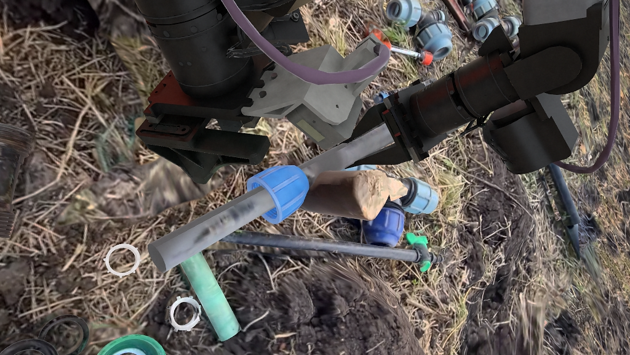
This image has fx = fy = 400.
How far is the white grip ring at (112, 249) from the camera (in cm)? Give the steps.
True size ≈ 3.4 cm
Opposite edges: (117, 244), (127, 274)
Size in the image = √((127 - 117)² + (274 - 244)²) = 32 px
Depth = focal length · true size / size in the image = 400 · 3.4 / 32 = 42.5 cm
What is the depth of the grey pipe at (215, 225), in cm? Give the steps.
True size ≈ 11.7 cm
Opposite edges: (152, 260), (270, 196)
Size in the image = √((270 - 152)² + (260 - 196)²) = 134 px
Depth = focal length · true size / size in the image = 400 · 11.7 / 134 = 34.9 cm
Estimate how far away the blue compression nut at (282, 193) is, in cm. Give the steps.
True size ≈ 5.2 cm
Opposite edges: (268, 168), (293, 212)
Size in the image = √((293 - 268)² + (212 - 168)²) = 51 px
Depth = focal length · true size / size in the image = 400 · 5.2 / 51 = 40.8 cm
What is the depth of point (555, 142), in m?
0.39
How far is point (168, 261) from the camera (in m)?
0.31
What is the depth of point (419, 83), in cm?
49.0
